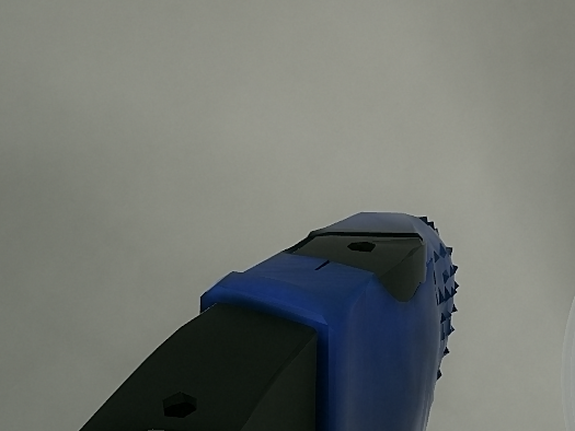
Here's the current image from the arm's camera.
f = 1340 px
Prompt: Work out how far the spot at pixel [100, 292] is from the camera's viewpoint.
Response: It's about 202 millimeters away.

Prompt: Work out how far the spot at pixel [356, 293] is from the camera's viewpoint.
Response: It's about 91 millimeters away.

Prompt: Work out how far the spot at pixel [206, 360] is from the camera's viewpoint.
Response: It's about 86 millimeters away.

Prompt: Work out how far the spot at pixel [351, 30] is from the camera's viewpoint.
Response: It's about 211 millimeters away.

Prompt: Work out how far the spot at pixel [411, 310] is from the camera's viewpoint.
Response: It's about 100 millimeters away.

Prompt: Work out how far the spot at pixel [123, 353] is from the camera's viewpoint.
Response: It's about 200 millimeters away.

